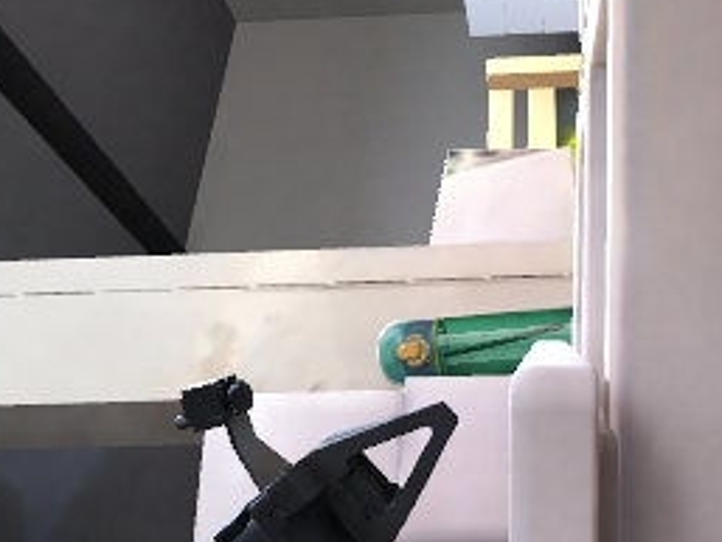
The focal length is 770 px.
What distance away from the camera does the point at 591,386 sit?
140 mm

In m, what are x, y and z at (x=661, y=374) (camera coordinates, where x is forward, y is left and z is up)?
(0.165, -0.068, -0.023)

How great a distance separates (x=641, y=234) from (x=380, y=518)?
0.294 metres

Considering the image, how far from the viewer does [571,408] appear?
139 mm

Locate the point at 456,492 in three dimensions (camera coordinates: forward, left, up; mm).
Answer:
(664, -82, -195)

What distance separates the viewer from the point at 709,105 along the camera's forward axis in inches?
6.55

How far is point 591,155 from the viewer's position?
0.298 metres

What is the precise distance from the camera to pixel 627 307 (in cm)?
16.8

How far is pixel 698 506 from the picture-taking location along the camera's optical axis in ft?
0.531

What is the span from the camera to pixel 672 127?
0.168 m

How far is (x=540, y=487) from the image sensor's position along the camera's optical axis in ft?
0.457

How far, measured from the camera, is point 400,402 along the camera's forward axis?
0.711 meters

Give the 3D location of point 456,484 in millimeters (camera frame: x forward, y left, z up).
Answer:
(668, -82, -188)

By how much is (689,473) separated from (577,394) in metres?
0.047

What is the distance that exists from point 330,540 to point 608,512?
1.000ft

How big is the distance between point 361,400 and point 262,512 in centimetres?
32.0
